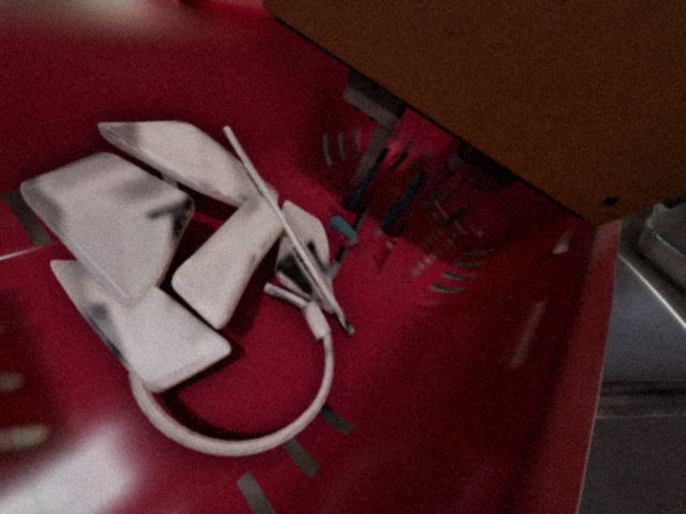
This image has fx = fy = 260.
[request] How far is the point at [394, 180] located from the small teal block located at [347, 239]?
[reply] The distance is about 93 mm.
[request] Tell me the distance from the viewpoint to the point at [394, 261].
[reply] Maybe 168 mm.
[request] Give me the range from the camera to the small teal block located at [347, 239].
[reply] About 155 mm.
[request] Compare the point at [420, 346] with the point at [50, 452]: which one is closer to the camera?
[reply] The point at [50, 452] is nearer.
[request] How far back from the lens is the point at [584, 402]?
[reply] Somewhere near 63 mm.
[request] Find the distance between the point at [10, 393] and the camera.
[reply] 79 mm from the camera.
